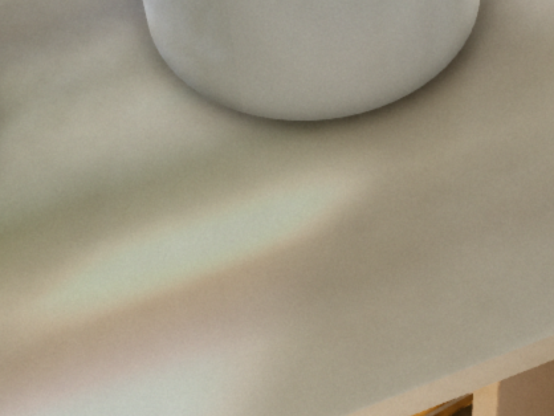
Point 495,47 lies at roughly 27.4 inches from the camera.
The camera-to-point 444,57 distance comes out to 27.0 inches.
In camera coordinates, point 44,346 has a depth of 24.8 inches.
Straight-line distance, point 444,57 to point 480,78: 0.6 inches.
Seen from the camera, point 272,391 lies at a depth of 24.2 inches.
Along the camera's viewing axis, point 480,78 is 27.1 inches out.
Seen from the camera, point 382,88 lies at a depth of 26.5 inches.
